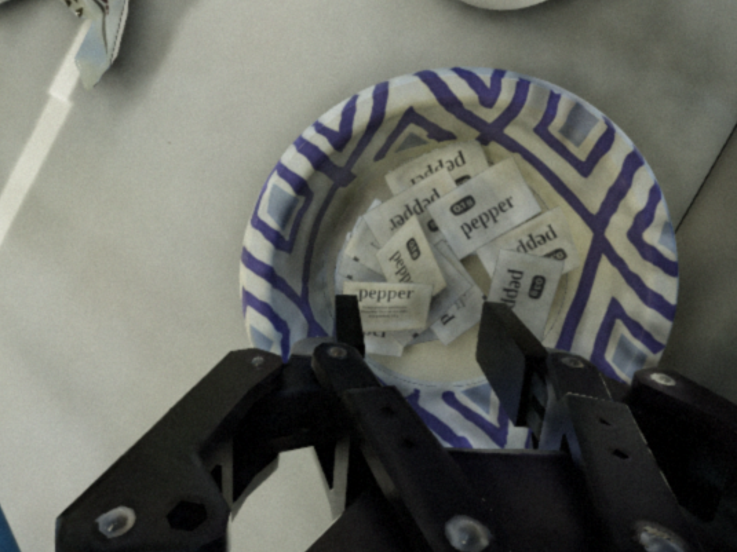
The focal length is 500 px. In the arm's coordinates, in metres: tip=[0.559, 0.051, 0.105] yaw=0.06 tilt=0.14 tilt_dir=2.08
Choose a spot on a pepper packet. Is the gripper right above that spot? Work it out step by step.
Pepper packet: pixel (404, 258)
Going straight down, the gripper lands at: (405, 301)
Offset right in the image: about -0.002 m
Offset up in the image: about 0.017 m
Image right, in the arm's axes = (cos(yaw), sin(yaw)) = (cos(0.06), sin(0.06)) = (0.998, 0.060)
Image up, in the arm's axes = (-sin(yaw), cos(yaw)) = (-0.060, 0.998)
Move = offset right * image right + offset up * image up = -0.002 * (0.998, 0.060) + 0.017 * (-0.060, 0.998) = (-0.003, 0.017) m
New position = tip + move = (0.559, 0.051) + (-0.003, 0.017) = (0.556, 0.068) m
Distance to move = sqrt((-0.003)^2 + 0.017^2) = 0.017 m
Lined up (within 0.02 m)? 0.017 < 0.02, so yes
